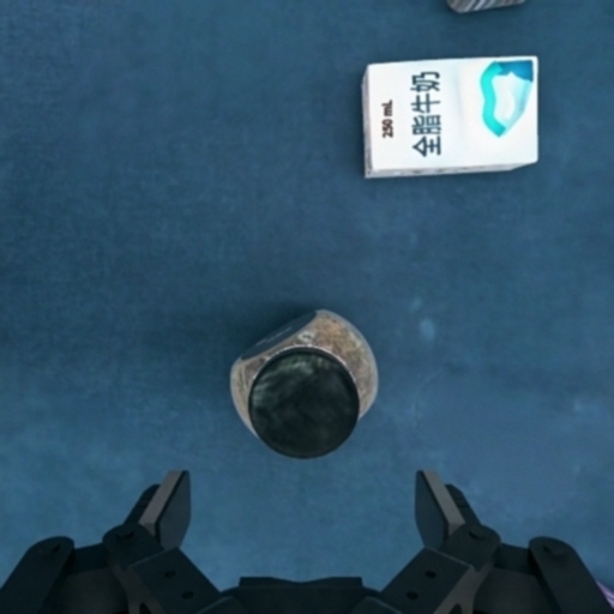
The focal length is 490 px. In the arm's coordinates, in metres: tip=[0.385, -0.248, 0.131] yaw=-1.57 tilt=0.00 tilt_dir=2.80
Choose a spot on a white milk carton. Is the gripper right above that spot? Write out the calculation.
White milk carton: pixel (456, 101)
Going straight down, the gripper lands at: (304, 410)
Gap right in the picture ≈ 0.092 m
Gap up in the picture ≈ 0.180 m
Picture right, in the arm's axes = (cos(yaw), sin(yaw)) = (cos(-1.57), sin(-1.57)) = (0.001, -1.000)
Picture up, in the arm's axes = (-sin(yaw), cos(yaw)) = (1.000, 0.001)
Move = gap right * picture right + gap up * picture up = 0.092 * (0.001, -1.000) + 0.180 * (1.000, 0.001) = (0.180, -0.092) m
Goal = tip + move = (0.385, -0.248) + (0.180, -0.092) = (0.565, -0.340) m
Distance to move = sqrt(0.180^2 + (-0.092)^2) = 0.202 m
Lined up (within 0.02 m)? 0.202 >= 0.02, so no
